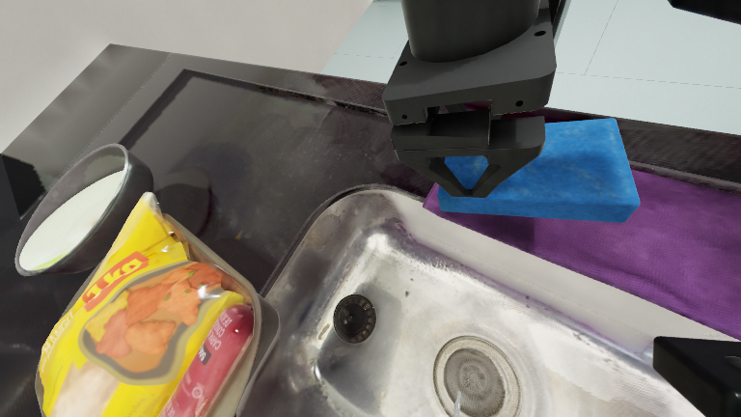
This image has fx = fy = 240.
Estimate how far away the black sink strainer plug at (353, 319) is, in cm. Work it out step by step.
Physical size ≈ 8.0 cm
Edge pixels: (333, 319), (376, 319)
Size in the image = 376 - 333 = 43 px
Distance from the camera = focal length · physical size / size in the image = 240 · 8.0 / 43 = 44.7 cm
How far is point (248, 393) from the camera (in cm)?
32.2
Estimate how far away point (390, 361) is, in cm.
40.5
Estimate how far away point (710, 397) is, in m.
0.110
